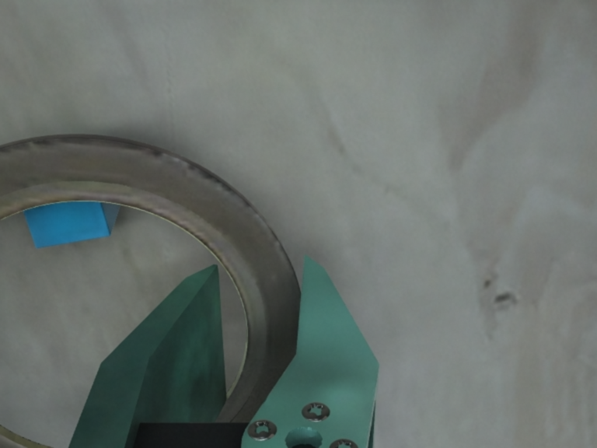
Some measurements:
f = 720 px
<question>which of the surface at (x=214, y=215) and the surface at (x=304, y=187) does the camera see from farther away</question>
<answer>The surface at (x=304, y=187) sits farther back.</answer>
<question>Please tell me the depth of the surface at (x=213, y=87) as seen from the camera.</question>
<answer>Around 189 millimetres.</answer>
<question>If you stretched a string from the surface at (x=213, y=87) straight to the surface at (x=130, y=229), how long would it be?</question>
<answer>The distance is about 48 millimetres.</answer>
